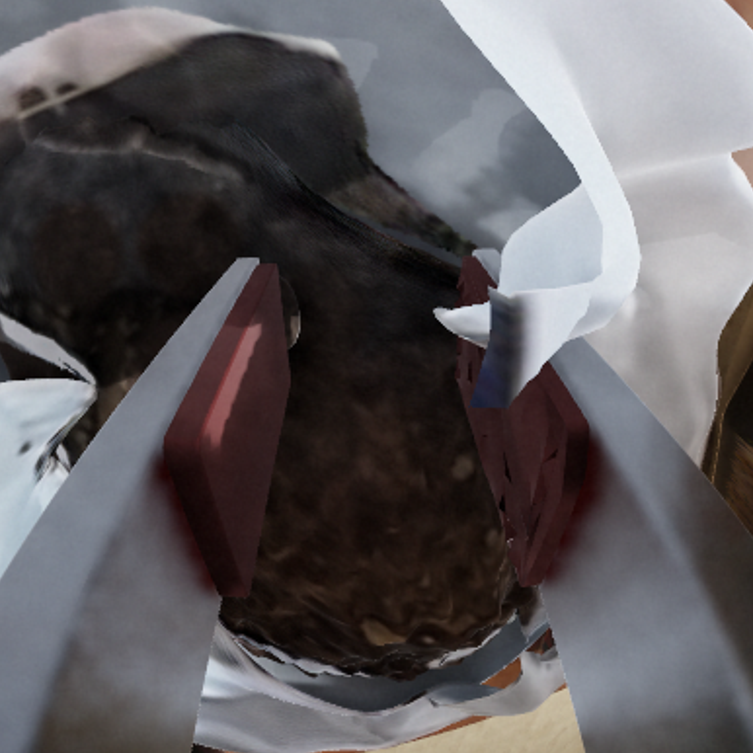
State the distance between the gripper fingertips and the surface at <428, 213>.
A. 28mm
B. 16mm
C. 82mm
D. 48mm
D
gripper to the surface at <748, 506> move?? left right up down fwd back
A. 146mm left, then 87mm down, then 21mm forward
B. 146mm right, then 87mm up, then 21mm forward
C. 146mm left, then 87mm up, then 21mm forward
D. 146mm right, then 87mm down, then 21mm forward
D
